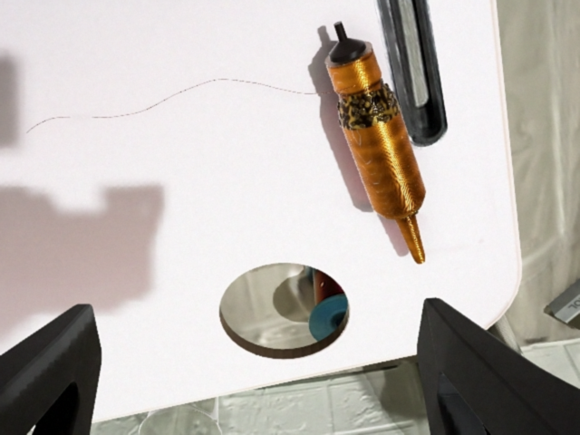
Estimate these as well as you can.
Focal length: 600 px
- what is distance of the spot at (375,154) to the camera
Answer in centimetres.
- The depth is 28 centimetres.
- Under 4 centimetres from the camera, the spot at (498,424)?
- no
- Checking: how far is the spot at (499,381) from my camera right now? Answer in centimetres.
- 8 centimetres, roughly.
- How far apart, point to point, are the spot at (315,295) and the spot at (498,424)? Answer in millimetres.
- My estimate is 567 millimetres.
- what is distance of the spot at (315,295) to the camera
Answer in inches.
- Looks like 25 inches.
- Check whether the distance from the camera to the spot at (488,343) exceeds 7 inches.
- no
